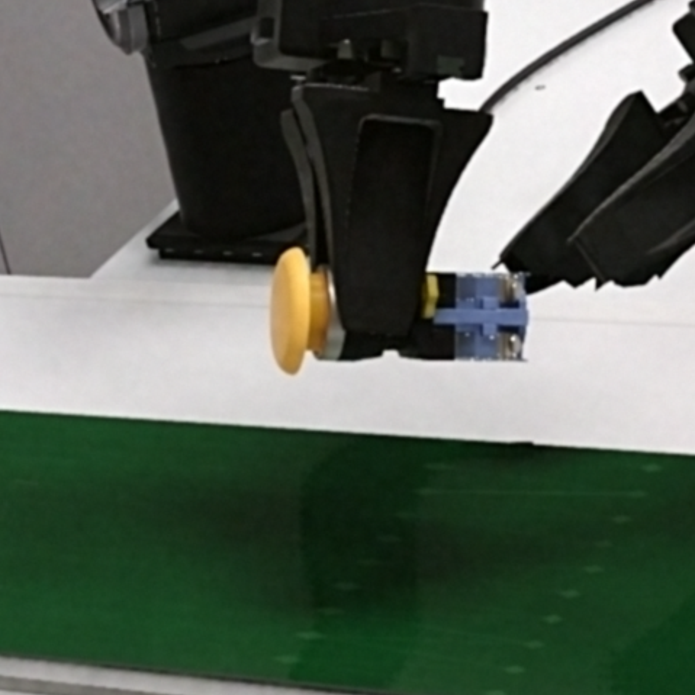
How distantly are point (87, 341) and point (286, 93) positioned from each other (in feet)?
0.450

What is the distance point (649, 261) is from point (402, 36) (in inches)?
4.13

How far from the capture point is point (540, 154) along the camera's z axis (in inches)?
57.25

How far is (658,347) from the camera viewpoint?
49.75 inches

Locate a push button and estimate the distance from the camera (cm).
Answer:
[449,325], 95.4 cm

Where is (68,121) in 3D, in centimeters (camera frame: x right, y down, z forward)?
(-18.4, -14.9, 211.7)

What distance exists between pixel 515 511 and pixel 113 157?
116.5 centimetres

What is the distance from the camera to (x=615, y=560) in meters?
1.000

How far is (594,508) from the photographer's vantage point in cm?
102.9

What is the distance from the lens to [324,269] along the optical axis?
0.955 m

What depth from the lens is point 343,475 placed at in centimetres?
107.9

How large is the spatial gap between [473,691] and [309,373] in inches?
14.59

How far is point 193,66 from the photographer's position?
1.381 meters

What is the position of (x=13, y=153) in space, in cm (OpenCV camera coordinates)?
(-21.4, -12.5, 206.1)

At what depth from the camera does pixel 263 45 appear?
0.961 m
